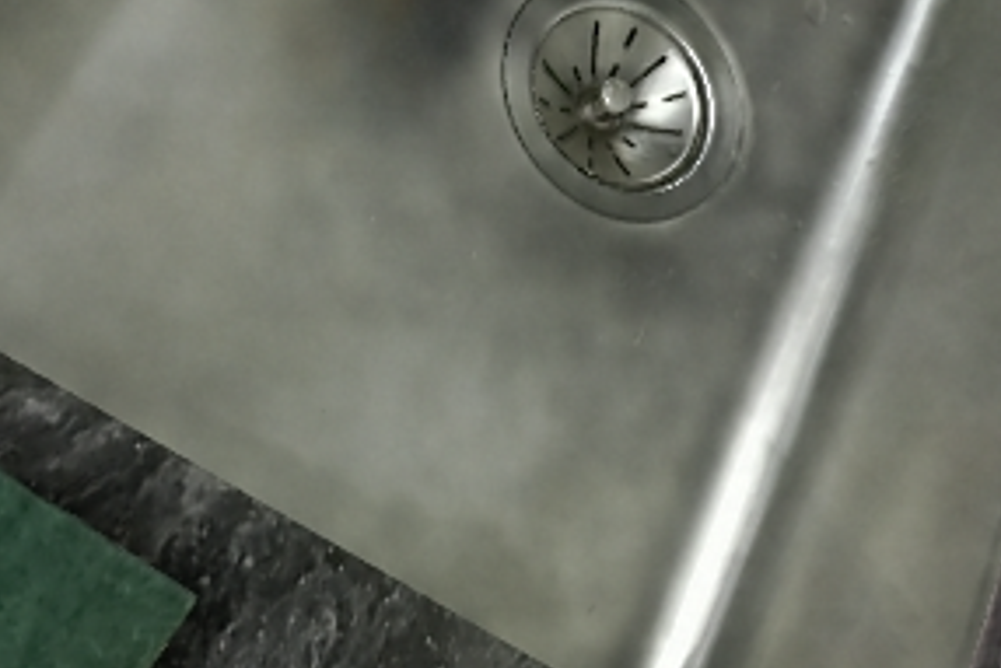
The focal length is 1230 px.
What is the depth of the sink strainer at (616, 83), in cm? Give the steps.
Actual size: about 8.2 cm
Opposite edges: (616, 7), (616, 184)
Size in pixels = 184 - 7 = 177 px
Depth = focal length * actual size / size in pixels = 1230 * 8.2 / 177 = 57.0 cm
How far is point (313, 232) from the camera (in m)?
0.469
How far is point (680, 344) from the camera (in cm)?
51.0
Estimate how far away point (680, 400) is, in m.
0.504
